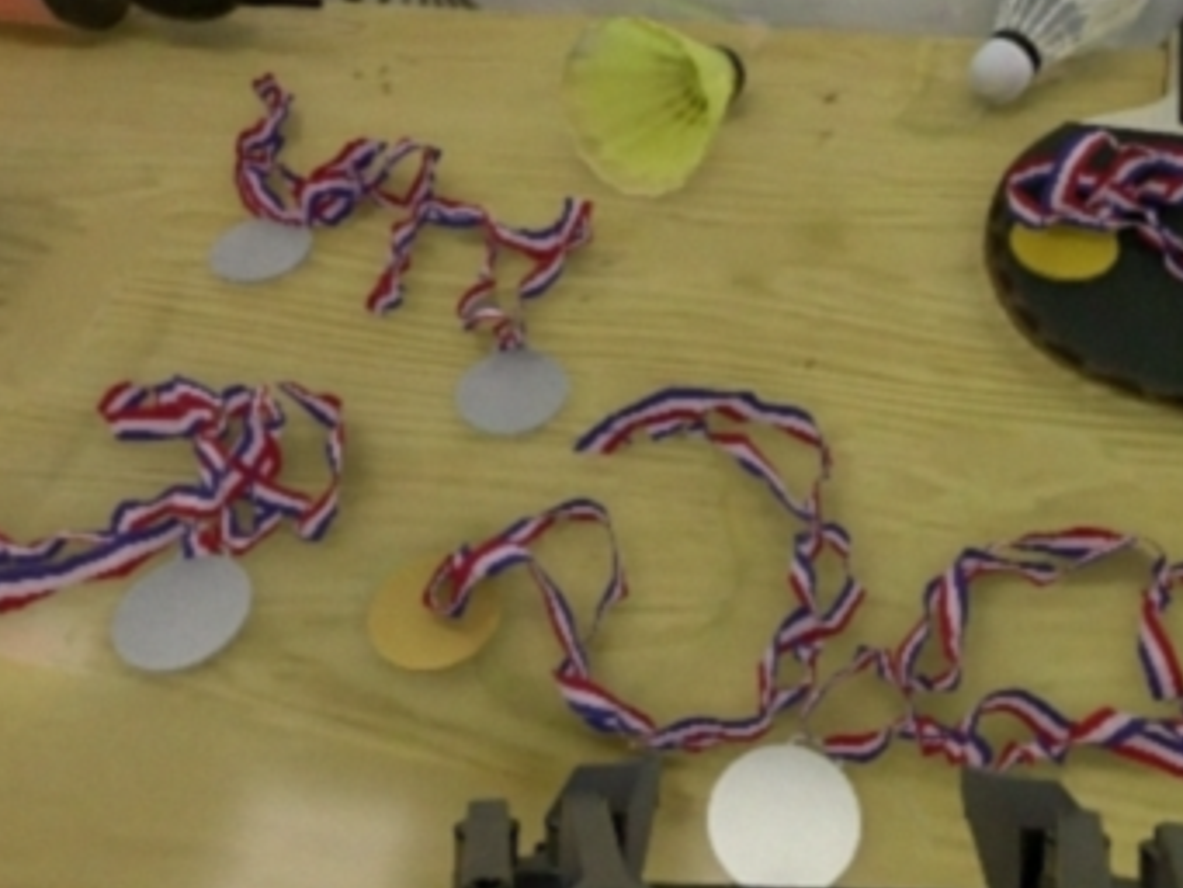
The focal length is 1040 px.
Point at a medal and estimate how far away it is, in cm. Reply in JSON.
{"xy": [497, 556], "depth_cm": 29.0}
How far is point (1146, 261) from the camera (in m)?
0.382
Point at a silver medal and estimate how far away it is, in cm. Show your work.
Location: (254, 258)
Edges: (212, 266), (311, 233)
Size in the image = √((311 - 212)² + (266 - 233)²) = 104 px
True size ≈ 3.9 cm
Distance = focal length × true size / size in the image = 1040 × 3.9 / 104 = 39.0 cm
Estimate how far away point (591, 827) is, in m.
0.135
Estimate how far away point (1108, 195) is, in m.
0.394
